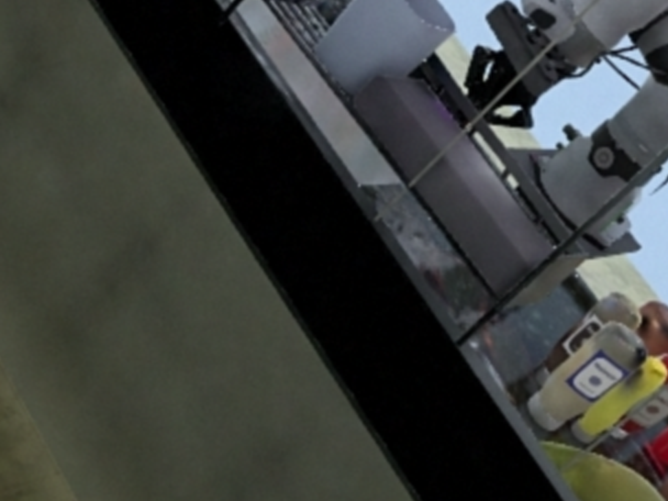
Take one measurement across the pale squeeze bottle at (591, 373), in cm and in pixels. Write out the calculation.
Actual size ≈ 14.3 cm
Endpoints: (548, 412), (635, 334)
Size in pixels = sqrt((635 - 548)^2 + (412 - 334)^2) = 117 px
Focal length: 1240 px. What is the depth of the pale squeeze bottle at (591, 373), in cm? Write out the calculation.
Distance = focal length * actual size / size in pixels = 1240 * 14.3 / 117 = 151.6 cm
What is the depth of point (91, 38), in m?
2.192
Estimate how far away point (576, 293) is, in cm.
183.7
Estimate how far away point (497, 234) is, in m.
1.211
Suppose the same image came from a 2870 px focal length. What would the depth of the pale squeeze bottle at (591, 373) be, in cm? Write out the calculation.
Distance = focal length * actual size / size in pixels = 2870 * 14.3 / 117 = 350.8 cm
